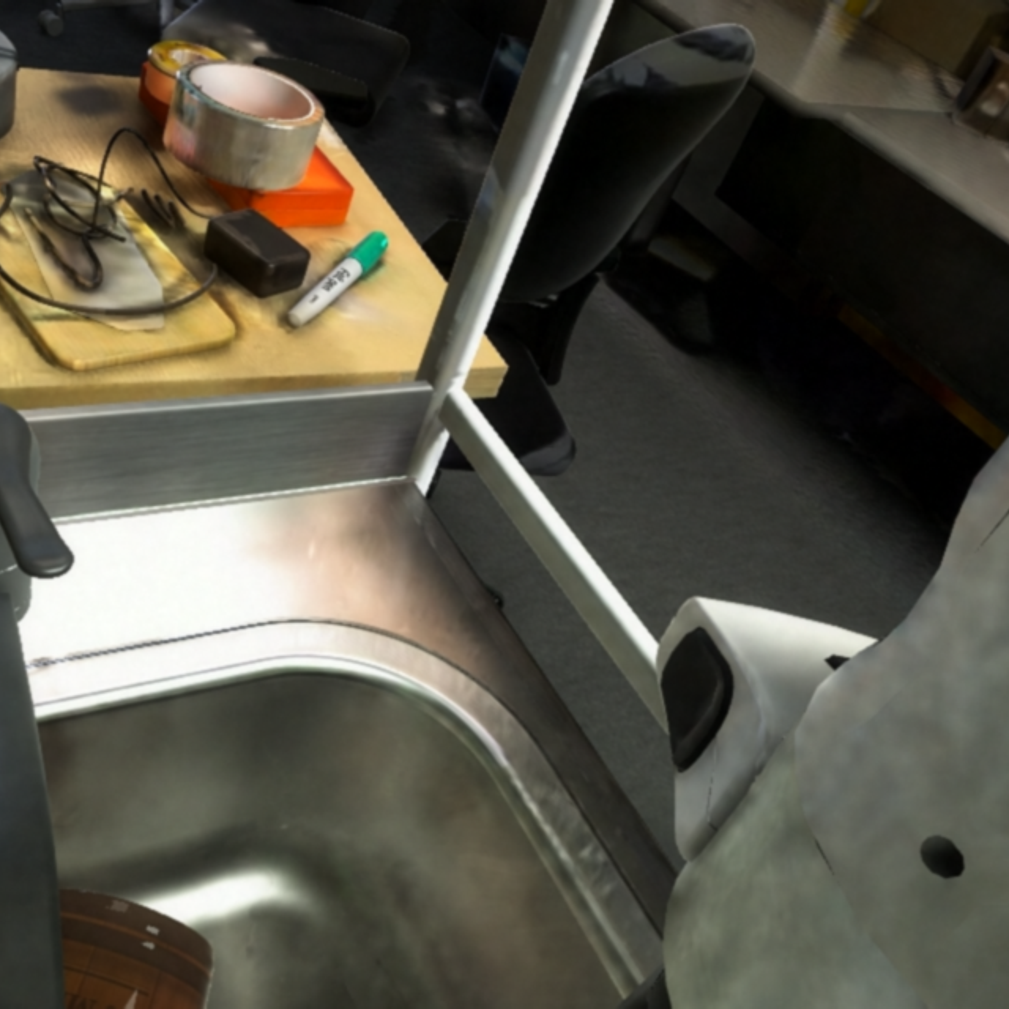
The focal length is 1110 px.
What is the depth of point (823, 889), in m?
0.15
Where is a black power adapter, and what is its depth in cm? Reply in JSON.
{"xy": [245, 262], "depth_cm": 71.3}
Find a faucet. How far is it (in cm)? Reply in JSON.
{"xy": [2, 872], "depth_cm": 27.2}
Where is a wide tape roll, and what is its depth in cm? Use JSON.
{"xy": [216, 126], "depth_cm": 73.6}
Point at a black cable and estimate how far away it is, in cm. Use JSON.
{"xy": [92, 234], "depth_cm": 69.4}
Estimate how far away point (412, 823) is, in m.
0.56
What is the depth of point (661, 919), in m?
0.47
